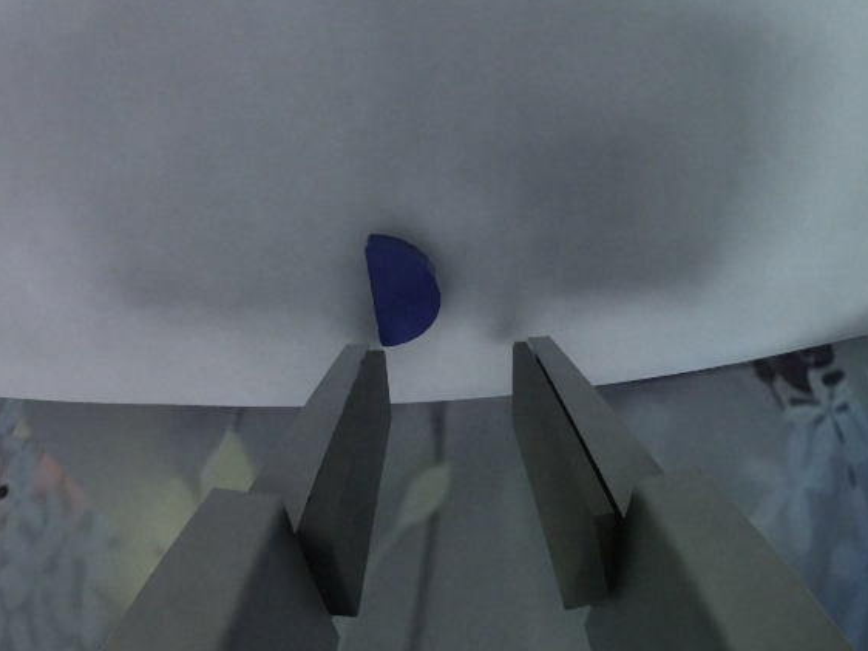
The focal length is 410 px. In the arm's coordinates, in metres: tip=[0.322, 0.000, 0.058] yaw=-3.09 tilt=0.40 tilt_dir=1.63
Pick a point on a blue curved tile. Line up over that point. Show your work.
Blue curved tile: at (403, 314)
Where the gripper would land: (445, 310)
Error right in the image: about -0.009 m
Error up in the image: about 0.004 m
Image right, in the arm's axes = (cos(yaw), sin(yaw)) = (cos(-3.09), sin(-3.09)) = (-0.999, -0.052)
Image up, in the arm's axes = (-sin(yaw), cos(yaw)) = (0.052, -0.999)
Move = error right * image right + error up * image up = -0.009 * (-0.999, -0.052) + 0.004 * (0.052, -0.999) = (0.009, -0.004) m
New position = tip + move = (0.322, 0.000) + (0.009, -0.004) = (0.331, -0.004) m
Length of the move = sqrt(0.009^2 + (-0.004)^2) = 0.010 m
Already lined up (within 0.02 m)? 0.010 < 0.02, so yes
